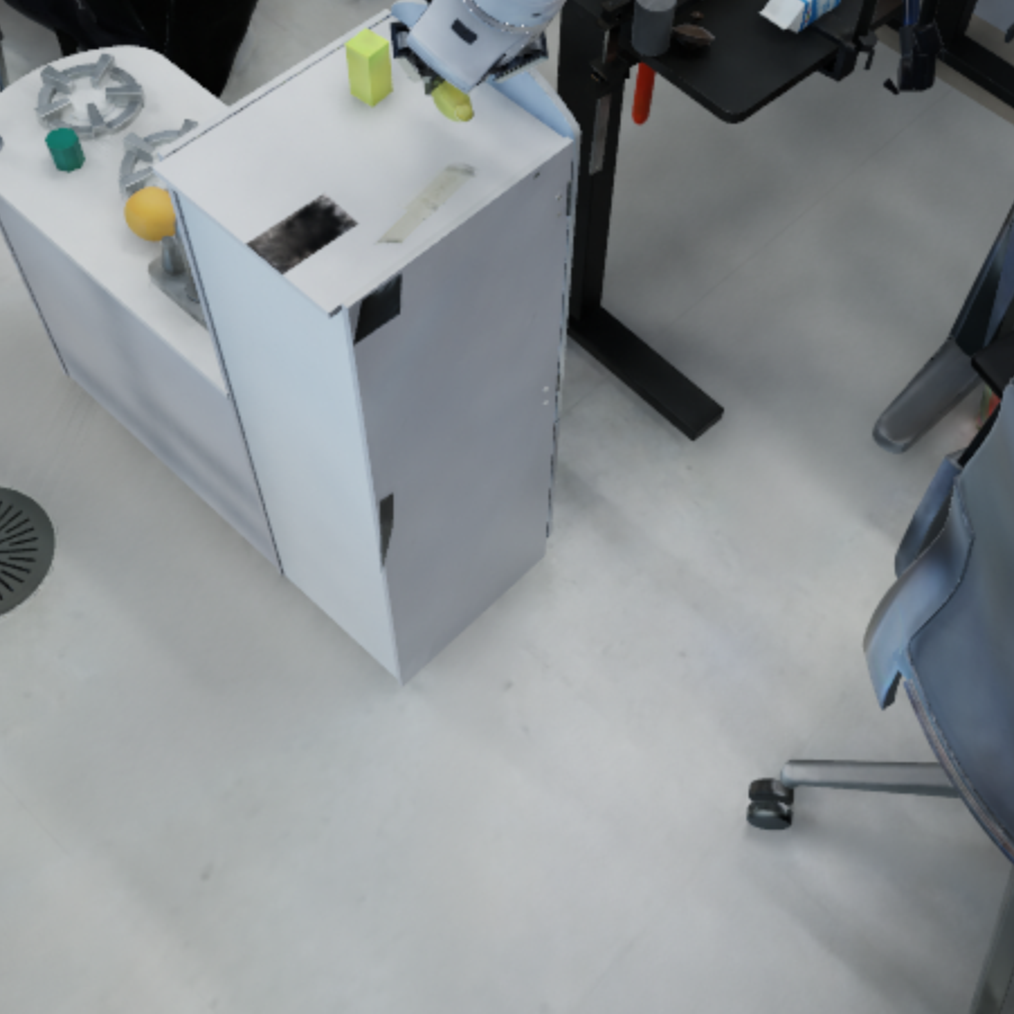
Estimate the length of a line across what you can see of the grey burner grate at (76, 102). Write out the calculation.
True size ≈ 13.6 cm
Endpoints: (36, 111), (143, 88)
Size in pixels = √((143 - 36)² + (111 - 88)²) = 109 px
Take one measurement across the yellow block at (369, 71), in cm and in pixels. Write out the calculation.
True size ≈ 7.0 cm
Endpoints: (364, 27), (373, 105)
Size in pixels = √((373 - 364)² + (105 - 27)²) = 79 px
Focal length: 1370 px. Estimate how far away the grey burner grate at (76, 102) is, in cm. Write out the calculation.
Depth = focal length × true size / size in pixels = 1370 × 13.6 / 109 = 170.9 cm
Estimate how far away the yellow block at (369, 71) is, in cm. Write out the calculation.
Depth = focal length × true size / size in pixels = 1370 × 7.0 / 79 = 121.4 cm
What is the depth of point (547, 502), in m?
1.865
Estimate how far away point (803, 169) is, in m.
2.444
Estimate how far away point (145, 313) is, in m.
1.623
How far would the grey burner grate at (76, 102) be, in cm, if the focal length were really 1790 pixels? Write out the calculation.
Depth = focal length × true size / size in pixels = 1790 × 13.6 / 109 = 223.3 cm
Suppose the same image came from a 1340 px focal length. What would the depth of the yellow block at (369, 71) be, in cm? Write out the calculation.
Depth = focal length × true size / size in pixels = 1340 × 7.0 / 79 = 118.7 cm
